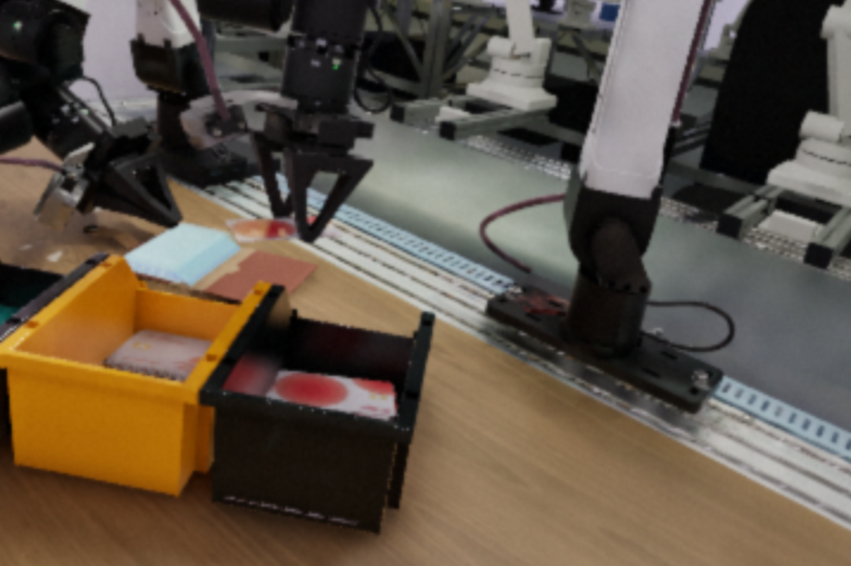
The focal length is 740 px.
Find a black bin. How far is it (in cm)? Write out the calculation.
Location: (288, 467)
Edge pixels: (204, 384), (415, 425)
Span in pixels = √((415 - 204)² + (425 - 384)²) = 215 px
Actual span ≈ 12.0 cm
Distance from the camera = focal length · actual span / span in pixels = 740 · 12.0 / 215 = 41.3 cm
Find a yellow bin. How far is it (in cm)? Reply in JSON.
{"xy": [53, 391], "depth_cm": 42.5}
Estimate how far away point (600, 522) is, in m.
0.474
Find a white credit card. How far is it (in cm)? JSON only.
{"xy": [177, 353], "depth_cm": 54.8}
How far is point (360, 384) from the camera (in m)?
0.550
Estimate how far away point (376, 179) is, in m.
1.048
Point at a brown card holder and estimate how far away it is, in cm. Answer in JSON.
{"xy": [219, 262], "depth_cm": 72.4}
